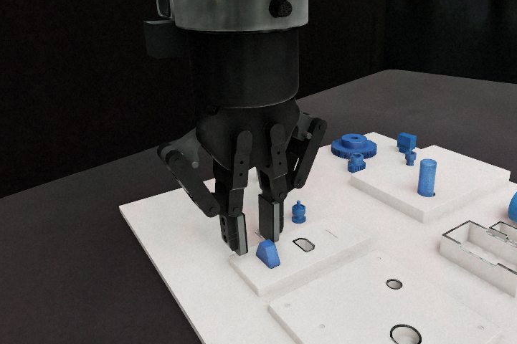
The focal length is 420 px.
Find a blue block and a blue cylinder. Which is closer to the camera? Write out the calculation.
Blue block: pixel (269, 249), depth ≈ 33.3 cm
Blue cylinder: pixel (427, 168), depth ≈ 41.5 cm
Depths: 33.3 < 41.5
Answer: blue block
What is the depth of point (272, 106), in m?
0.301
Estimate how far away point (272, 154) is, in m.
0.307
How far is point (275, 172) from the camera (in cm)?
31.4
